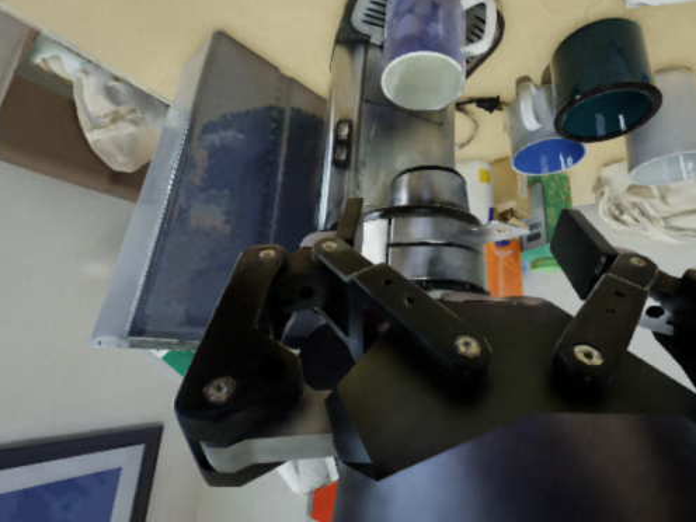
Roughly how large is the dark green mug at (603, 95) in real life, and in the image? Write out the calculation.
True span ≈ 13.2 cm
Edges: (583, 25), (615, 138)
Span in pixels = √((615 − 583)² + (138 − 25)²) = 117 px
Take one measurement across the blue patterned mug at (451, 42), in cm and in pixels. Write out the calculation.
True span ≈ 9.4 cm
Edges: (384, 37), (489, 45)
Span in pixels = √((489 − 384)² + (45 − 37)²) = 105 px
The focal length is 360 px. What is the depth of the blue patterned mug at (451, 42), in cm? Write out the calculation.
Distance = focal length × true span / span in pixels = 360 × 9.4 / 105 = 32.2 cm
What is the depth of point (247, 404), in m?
0.067
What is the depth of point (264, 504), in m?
1.099
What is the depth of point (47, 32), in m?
0.434
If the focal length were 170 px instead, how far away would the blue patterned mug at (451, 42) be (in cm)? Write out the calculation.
Distance = focal length × true span / span in pixels = 170 × 9.4 / 105 = 15.2 cm
